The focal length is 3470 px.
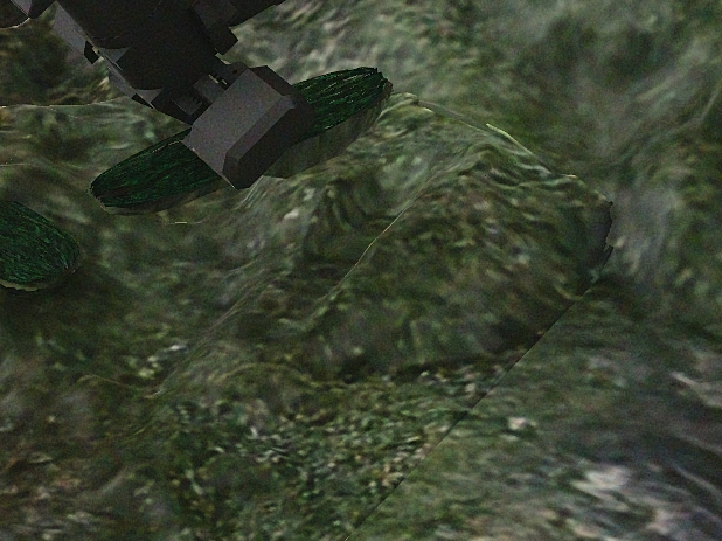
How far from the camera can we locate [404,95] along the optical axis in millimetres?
2178

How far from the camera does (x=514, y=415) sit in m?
2.015

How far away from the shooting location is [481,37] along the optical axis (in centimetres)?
219.3

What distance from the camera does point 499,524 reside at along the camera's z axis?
6.381ft

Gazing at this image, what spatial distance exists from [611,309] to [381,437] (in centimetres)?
18.0

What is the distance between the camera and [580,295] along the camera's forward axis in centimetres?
210.0

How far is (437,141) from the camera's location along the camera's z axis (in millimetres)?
2142

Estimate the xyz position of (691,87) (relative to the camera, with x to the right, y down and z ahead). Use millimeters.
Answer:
(203, -113, 2133)

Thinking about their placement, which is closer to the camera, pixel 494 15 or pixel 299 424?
pixel 299 424

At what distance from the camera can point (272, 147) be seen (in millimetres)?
1902

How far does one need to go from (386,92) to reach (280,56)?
0.712 feet

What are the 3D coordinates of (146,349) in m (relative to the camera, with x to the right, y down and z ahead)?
(-0.127, 0.047, 2.064)

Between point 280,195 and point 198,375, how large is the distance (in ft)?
0.504

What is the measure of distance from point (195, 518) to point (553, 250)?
0.990 feet

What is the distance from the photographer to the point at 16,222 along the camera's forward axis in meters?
2.097

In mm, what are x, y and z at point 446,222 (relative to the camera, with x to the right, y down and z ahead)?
(51, -29, 2079)

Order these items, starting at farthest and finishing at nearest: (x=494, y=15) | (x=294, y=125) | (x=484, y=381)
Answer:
(x=494, y=15) > (x=484, y=381) > (x=294, y=125)

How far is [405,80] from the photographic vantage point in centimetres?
218.6

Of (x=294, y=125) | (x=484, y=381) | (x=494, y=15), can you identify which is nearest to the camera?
(x=294, y=125)

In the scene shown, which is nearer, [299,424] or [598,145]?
[299,424]

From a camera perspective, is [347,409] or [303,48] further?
[303,48]

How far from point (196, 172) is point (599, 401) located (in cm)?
27.1

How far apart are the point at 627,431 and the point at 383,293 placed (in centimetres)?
16.9
